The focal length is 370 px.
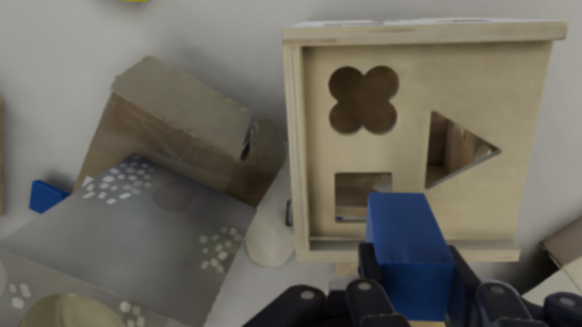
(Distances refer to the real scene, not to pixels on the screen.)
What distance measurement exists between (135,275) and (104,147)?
0.14 meters

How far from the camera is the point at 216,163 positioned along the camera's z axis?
12.04 inches

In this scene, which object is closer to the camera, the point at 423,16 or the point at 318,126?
the point at 318,126

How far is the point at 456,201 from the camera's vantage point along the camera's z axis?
8.55 inches

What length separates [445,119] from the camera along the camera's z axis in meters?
0.32

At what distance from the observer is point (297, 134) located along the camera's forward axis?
20.0cm

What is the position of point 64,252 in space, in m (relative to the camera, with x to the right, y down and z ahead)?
(-0.120, 0.048, 0.209)

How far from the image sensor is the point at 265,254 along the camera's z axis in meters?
0.40

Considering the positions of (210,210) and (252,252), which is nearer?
(210,210)

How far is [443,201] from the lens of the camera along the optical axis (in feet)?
0.71

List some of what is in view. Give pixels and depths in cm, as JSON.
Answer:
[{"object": "brown cardboard box", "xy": [172, 104], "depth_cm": 30.2}, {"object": "grey box", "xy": [118, 277], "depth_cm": 20.8}, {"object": "wooden toy box", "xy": [425, 123], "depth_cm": 20.1}, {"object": "blue block", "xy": [401, 219], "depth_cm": 16.4}]

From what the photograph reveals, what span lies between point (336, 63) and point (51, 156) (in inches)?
12.70

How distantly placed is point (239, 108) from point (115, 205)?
116 mm

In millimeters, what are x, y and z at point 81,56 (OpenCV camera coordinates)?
(-183, -94, 343)

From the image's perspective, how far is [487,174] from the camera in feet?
0.68

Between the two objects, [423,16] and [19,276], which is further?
[423,16]

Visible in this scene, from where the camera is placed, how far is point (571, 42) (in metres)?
0.29

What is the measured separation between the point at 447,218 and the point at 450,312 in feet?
0.31
